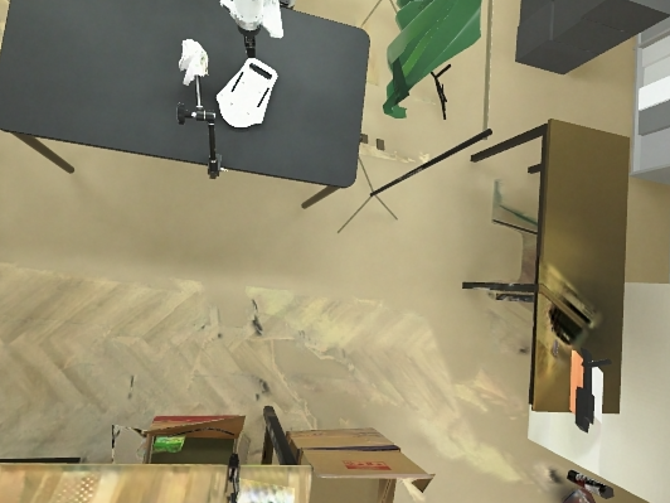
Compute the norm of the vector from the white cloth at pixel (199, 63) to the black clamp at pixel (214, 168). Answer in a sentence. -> The segment joining the white cloth at pixel (199, 63) and the black clamp at pixel (214, 168) has a length of 1.1 feet.
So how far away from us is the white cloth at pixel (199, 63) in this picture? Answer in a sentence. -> The white cloth at pixel (199, 63) has a depth from the camera of 4.8 feet.
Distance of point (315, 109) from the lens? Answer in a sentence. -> The z-distance from the camera to point (315, 109) is 5.9 feet.
